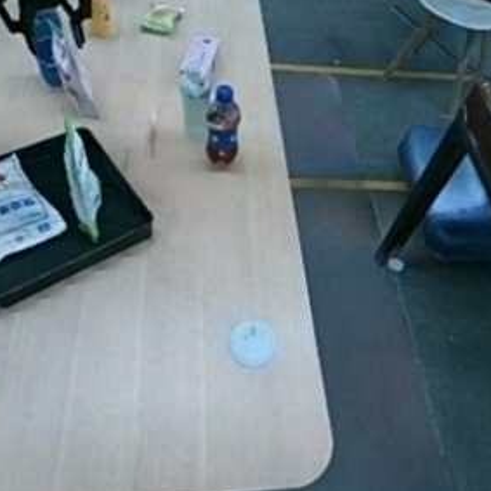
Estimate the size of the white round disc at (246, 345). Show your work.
Actual size ≈ 7.6 cm
Edges: (227, 345), (277, 345)
Size in the image = 277 − 227 = 50 px
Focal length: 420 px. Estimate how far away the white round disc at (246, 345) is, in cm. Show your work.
Distance from the camera = focal length × actual size / size in the image = 420 × 7.6 / 50 = 63.8 cm
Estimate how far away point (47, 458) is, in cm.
53.9
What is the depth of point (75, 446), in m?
0.549
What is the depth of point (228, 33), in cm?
108.0
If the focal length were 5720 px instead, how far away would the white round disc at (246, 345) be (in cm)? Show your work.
Distance from the camera = focal length × actual size / size in the image = 5720 × 7.6 / 50 = 869.4 cm
